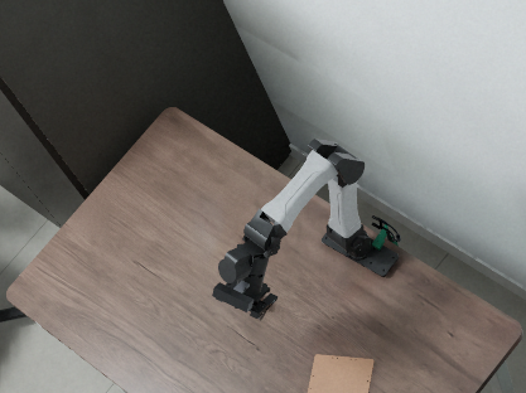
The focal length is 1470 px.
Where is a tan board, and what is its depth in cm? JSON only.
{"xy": [333, 378], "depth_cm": 353.9}
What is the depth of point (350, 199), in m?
3.43
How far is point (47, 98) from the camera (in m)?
3.66
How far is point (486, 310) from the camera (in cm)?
351.3
